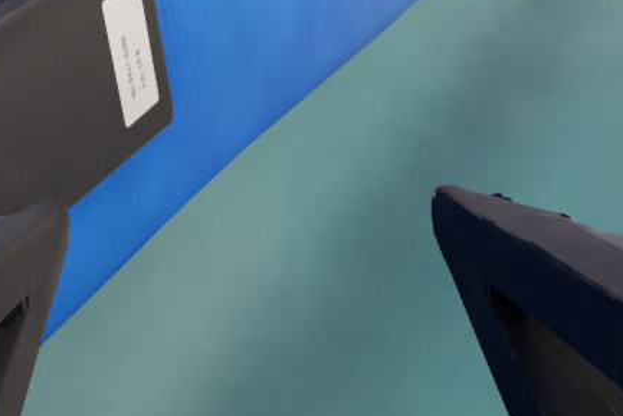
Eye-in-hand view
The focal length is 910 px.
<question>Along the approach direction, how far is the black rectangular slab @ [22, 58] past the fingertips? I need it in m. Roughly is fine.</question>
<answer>0.08 meters</answer>
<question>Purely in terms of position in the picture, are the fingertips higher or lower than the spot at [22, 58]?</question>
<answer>lower</answer>
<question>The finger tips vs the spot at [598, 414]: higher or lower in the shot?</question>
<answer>higher</answer>
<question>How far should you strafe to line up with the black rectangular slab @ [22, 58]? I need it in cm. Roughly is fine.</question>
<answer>6 centimeters left</answer>
